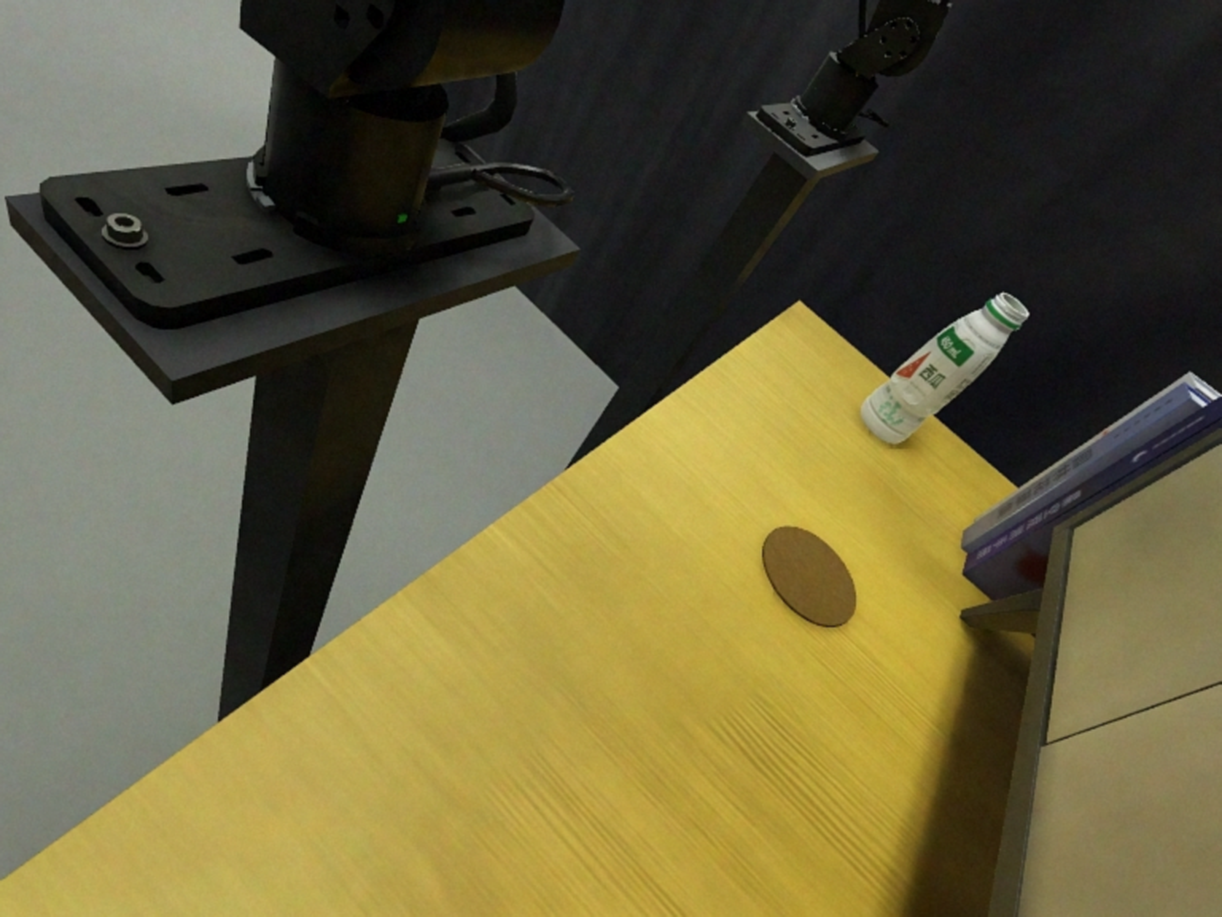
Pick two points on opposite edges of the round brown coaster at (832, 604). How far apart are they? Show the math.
Real span ≈ 9.9 cm
Opposite edges: (767, 535), (851, 618)
Span in the image = √((851 - 767)² + (618 - 535)²) = 118 px
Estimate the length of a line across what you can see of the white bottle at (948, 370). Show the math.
Real span ≈ 6.3 cm
Opposite edges: (925, 344), (964, 388)
Span in the image = √((964 - 925)² + (388 - 344)²) = 59 px
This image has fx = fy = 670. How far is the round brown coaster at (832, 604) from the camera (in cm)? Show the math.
Depth = focal length × real span / span in the image = 670 × 9.9 / 118 = 56.2 cm
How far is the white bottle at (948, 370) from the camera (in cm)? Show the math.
Depth = focal length × real span / span in the image = 670 × 6.3 / 59 = 71.5 cm
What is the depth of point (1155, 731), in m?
0.334
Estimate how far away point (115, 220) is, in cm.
22.6
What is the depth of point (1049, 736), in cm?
39.4
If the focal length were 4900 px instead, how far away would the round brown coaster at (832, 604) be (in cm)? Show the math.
Depth = focal length × real span / span in the image = 4900 × 9.9 / 118 = 411.1 cm
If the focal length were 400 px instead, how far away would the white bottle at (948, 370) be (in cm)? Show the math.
Depth = focal length × real span / span in the image = 400 × 6.3 / 59 = 42.7 cm
